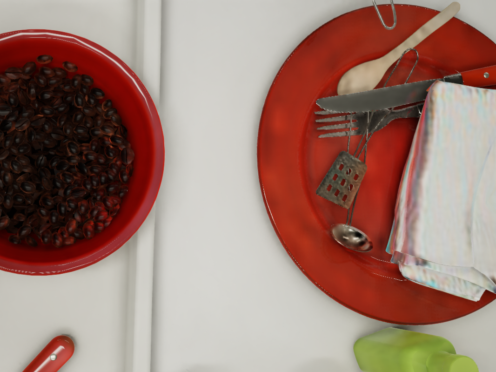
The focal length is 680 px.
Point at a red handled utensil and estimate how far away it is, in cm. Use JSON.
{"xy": [60, 348], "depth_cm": 47.5}
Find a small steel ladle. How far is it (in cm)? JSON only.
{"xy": [353, 236], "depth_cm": 54.2}
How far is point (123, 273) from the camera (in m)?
0.501
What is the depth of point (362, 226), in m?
0.548
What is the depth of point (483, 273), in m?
0.520
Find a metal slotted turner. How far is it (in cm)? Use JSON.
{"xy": [357, 169], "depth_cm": 54.7}
